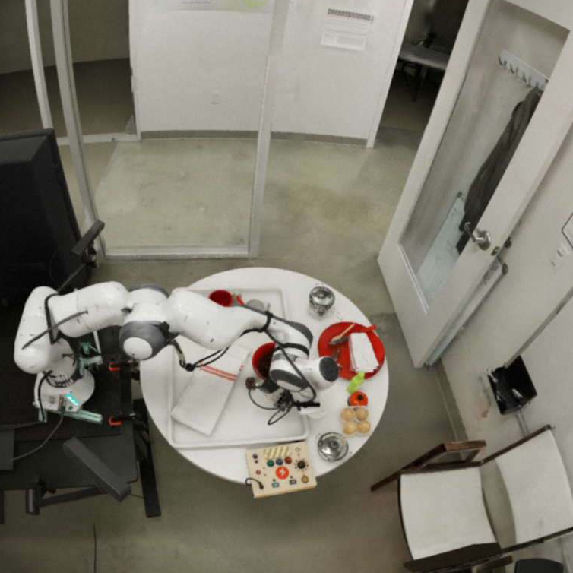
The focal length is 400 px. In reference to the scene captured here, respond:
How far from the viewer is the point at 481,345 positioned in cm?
187.4

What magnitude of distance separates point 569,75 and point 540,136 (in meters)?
0.272

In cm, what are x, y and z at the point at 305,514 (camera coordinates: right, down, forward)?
(7.6, 108.3, 171.2)

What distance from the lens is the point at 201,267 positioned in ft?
8.809

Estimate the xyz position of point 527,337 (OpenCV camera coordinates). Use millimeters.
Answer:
(1045, 218, 1525)

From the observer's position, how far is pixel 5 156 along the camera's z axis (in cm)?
159.3

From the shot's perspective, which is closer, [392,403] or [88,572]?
[88,572]

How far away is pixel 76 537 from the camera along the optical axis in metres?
1.472

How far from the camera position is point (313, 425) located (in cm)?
127.8

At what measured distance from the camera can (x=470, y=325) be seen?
6.485 ft

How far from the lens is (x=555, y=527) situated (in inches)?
43.09

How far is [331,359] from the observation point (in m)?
1.048

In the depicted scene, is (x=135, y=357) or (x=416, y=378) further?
(x=416, y=378)

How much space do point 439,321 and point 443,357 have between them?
330 mm

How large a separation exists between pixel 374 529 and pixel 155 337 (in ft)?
4.968

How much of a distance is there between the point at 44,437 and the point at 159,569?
0.881 m

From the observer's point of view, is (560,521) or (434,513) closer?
(560,521)
